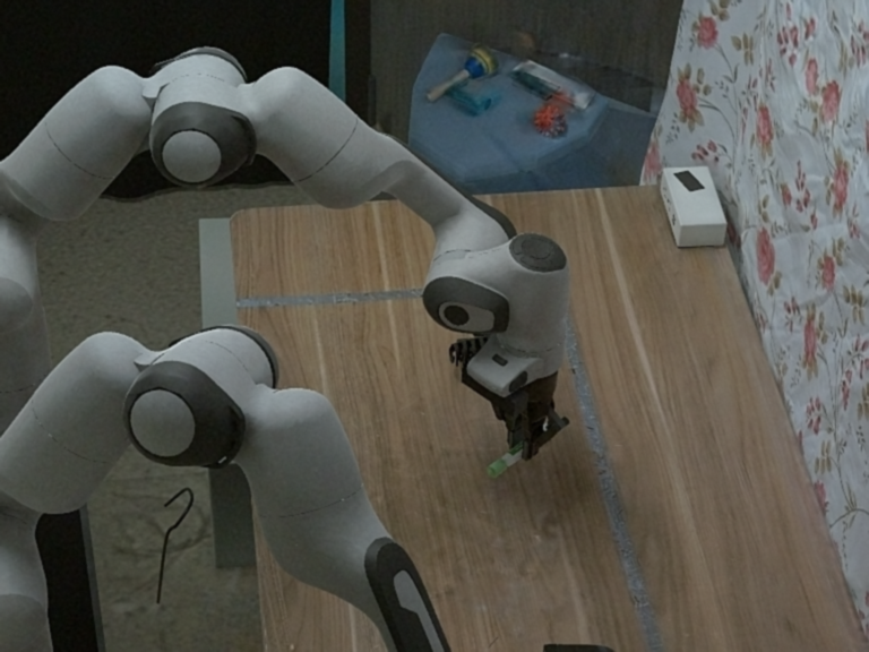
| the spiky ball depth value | 4.23 m |
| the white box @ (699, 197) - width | 0.08 m |
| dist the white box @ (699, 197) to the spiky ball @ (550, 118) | 1.01 m |
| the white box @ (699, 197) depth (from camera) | 3.26 m |
